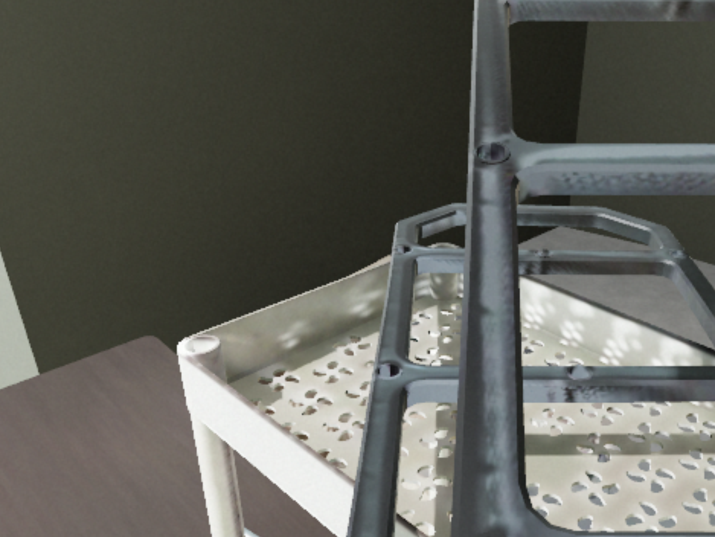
Q1. What's the camera's distance to the spot at pixel (529,469)?
a) 137.2 cm b) 48.3 cm c) 81.4 cm d) 28.7 cm
A1. d

Q2. What's the camera's distance to the spot at pixel (232,528)?
a) 54.7 cm b) 17.6 cm c) 37.5 cm d) 25.7 cm
A2. c

Q3. What's the spatial distance between the spot at pixel (529,469) and the spot at pixel (119,122)?
a) 173.5 cm b) 355.0 cm
A3. a

